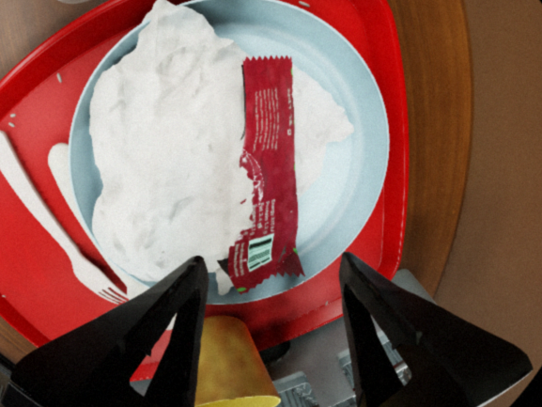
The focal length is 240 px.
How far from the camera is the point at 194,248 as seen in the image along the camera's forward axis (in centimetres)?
12.9

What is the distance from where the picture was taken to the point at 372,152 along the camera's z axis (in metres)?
0.148

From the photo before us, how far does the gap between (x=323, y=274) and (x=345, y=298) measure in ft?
0.425

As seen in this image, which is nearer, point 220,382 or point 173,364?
point 173,364

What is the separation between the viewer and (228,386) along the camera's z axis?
132mm

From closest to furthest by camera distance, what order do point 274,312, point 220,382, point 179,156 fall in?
point 179,156, point 220,382, point 274,312

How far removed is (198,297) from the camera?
8.8cm

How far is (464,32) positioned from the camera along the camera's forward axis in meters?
0.135

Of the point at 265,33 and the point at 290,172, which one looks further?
the point at 290,172

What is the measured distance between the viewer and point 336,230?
17.5cm

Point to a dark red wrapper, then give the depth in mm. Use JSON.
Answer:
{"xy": [259, 76], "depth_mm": 95}

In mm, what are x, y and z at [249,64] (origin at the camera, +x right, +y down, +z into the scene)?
(-9, -56, 88)

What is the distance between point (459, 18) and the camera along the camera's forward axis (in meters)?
0.128

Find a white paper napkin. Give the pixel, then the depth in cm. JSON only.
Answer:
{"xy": [165, 106], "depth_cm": 9.1}

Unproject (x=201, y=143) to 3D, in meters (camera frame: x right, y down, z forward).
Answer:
(-0.030, -0.025, 0.099)

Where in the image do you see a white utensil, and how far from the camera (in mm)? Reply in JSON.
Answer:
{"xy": [26, 191], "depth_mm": 100}

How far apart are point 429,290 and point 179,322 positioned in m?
0.414

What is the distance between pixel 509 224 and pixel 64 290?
447mm

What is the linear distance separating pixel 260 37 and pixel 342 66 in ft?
0.158

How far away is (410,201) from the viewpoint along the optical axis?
0.208 metres
